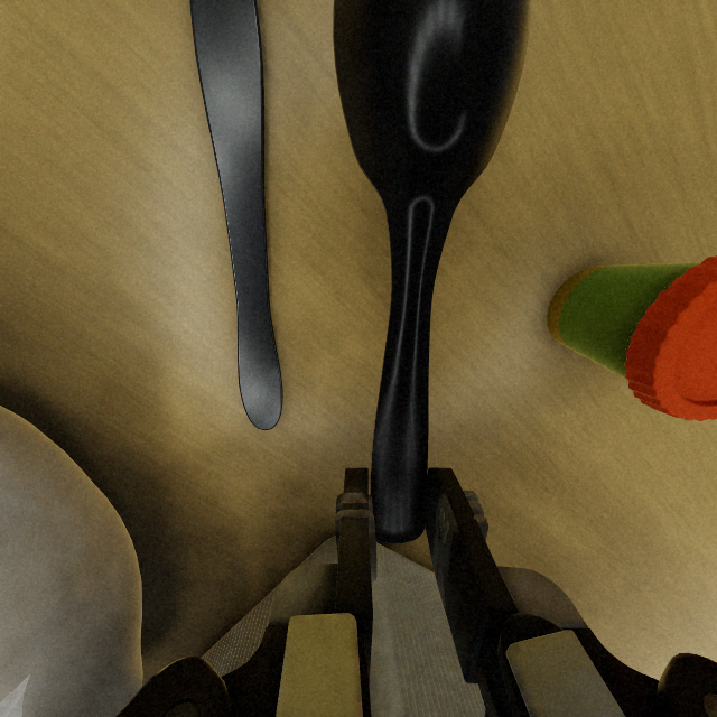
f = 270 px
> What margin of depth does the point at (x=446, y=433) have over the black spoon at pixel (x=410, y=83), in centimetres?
10.6 centimeters
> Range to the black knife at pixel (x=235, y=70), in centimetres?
8.6 centimeters
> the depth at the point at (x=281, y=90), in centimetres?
9.1 centimeters
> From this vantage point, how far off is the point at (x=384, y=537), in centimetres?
8.6 centimeters
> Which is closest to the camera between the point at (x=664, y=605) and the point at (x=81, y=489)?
the point at (x=81, y=489)
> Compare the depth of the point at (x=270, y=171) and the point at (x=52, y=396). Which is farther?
the point at (x=52, y=396)
